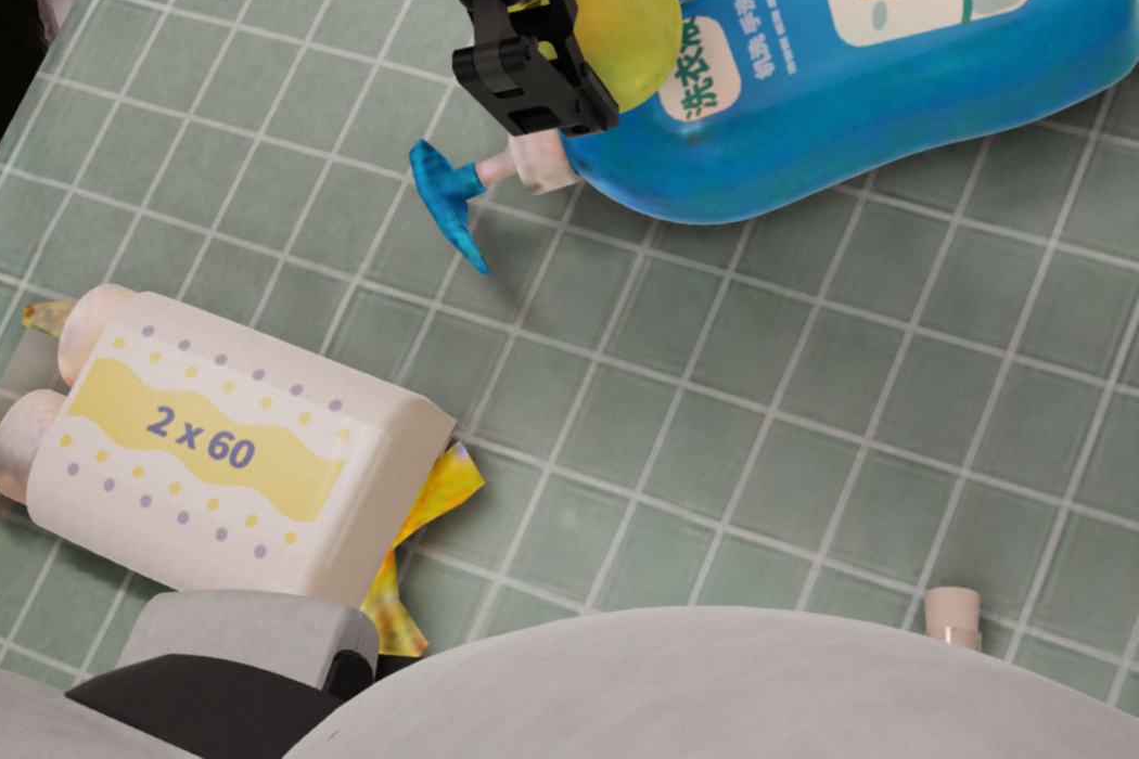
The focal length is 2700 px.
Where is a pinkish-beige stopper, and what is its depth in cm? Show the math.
Location: (963, 600)
Edges: (925, 607), (979, 609)
Apparent span = √((979 − 925)² + (609 − 607)²) = 54 px
Actual span ≈ 1.8 cm
Depth = focal length × actual span ÷ apparent span = 2700 × 1.8 ÷ 54 = 90.0 cm
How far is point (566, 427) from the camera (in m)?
1.046
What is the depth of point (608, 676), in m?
0.254
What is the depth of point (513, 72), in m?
0.884
